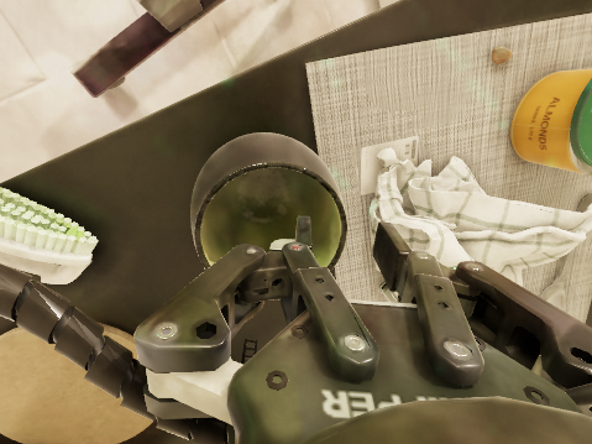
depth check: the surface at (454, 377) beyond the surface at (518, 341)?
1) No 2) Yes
1)
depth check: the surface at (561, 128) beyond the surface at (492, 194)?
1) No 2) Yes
1)
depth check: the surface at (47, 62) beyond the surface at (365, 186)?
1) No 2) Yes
2)
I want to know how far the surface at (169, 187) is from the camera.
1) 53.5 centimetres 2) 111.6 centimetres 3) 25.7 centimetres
3)
